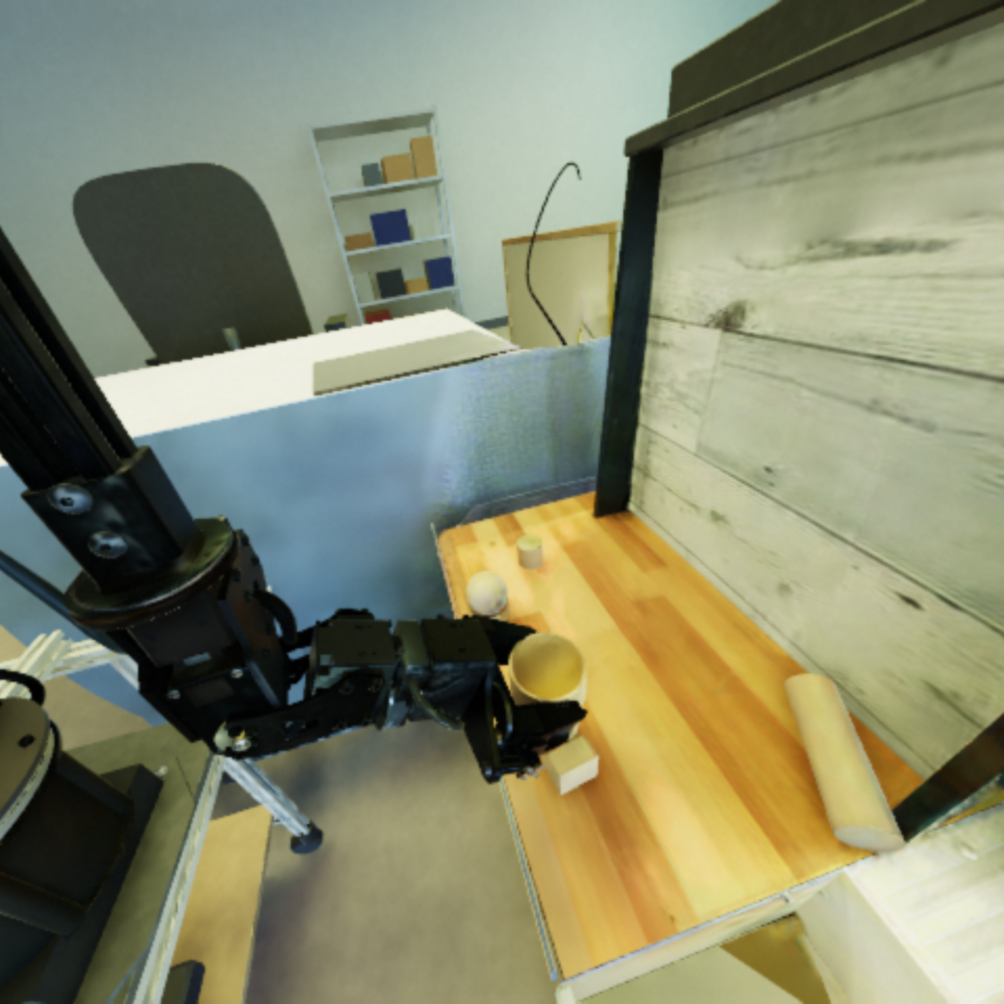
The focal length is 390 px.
Query: the long cylinder at (852, 779), width
Result: 3.1 cm
Query: What distance separates the long cylinder at (852, 779) from the camera?
Result: 22.3 cm
